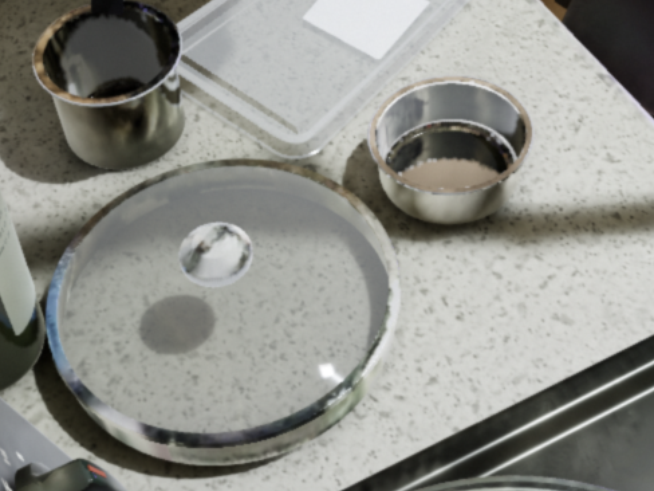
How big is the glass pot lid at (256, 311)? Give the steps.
Real span ≈ 22.1 cm
Opposite edges: (45, 311), (399, 311)
Apparent span = 399 - 45 = 354 px
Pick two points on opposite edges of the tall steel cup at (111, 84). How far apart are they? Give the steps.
Real span ≈ 9.3 cm
Opposite edges: (42, 87), (179, 82)
Apparent span = √((179 - 42)² + (87 - 82)²) = 137 px
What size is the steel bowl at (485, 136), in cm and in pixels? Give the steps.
Real span ≈ 10.7 cm
Opposite edges: (368, 149), (530, 149)
Apparent span = 530 - 368 = 162 px
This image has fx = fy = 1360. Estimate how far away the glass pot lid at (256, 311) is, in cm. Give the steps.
Distance = focal length × real span / apparent span = 1360 × 22.1 / 354 = 84.9 cm
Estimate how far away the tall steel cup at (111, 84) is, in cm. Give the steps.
Distance = focal length × real span / apparent span = 1360 × 9.3 / 137 = 92.3 cm
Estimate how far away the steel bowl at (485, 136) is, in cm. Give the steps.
Distance = focal length × real span / apparent span = 1360 × 10.7 / 162 = 89.8 cm
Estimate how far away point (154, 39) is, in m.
0.963
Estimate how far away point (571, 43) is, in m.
1.017
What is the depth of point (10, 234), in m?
0.782
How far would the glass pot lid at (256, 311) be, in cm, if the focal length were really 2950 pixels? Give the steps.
Distance = focal length × real span / apparent span = 2950 × 22.1 / 354 = 184.2 cm
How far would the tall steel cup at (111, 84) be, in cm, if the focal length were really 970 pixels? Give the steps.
Distance = focal length × real span / apparent span = 970 × 9.3 / 137 = 65.8 cm
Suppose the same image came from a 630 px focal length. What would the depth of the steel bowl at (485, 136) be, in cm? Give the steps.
Distance = focal length × real span / apparent span = 630 × 10.7 / 162 = 41.6 cm
